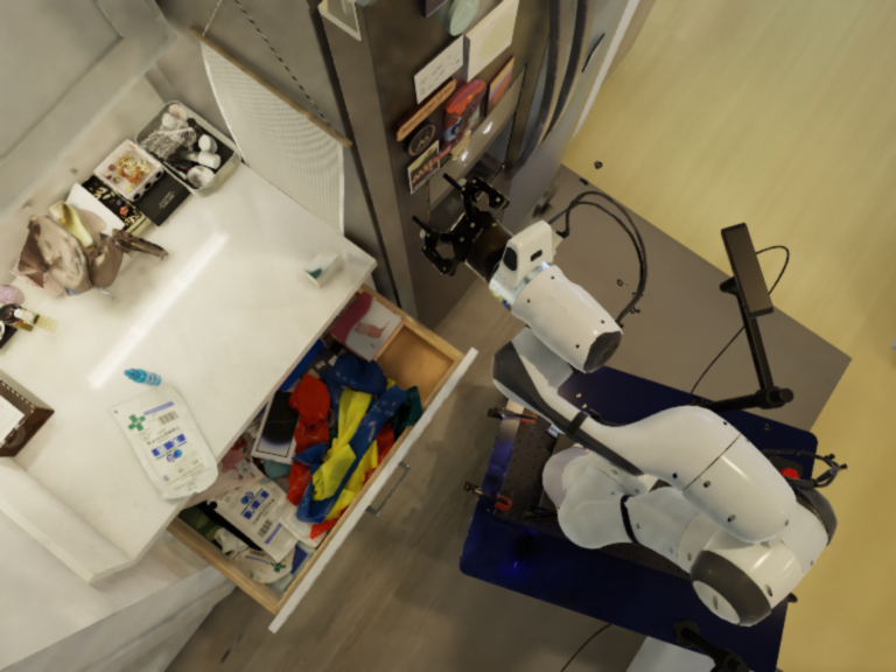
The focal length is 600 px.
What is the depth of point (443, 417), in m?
2.249
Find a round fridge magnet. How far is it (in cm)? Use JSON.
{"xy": [411, 145], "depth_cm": 83.7}
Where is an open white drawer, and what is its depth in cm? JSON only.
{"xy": [411, 354], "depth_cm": 155.2}
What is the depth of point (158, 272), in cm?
137.3
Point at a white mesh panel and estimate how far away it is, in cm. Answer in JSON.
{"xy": [308, 172], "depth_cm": 109.7}
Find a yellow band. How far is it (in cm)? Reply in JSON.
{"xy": [335, 470], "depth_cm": 140.7}
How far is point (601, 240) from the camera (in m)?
2.407
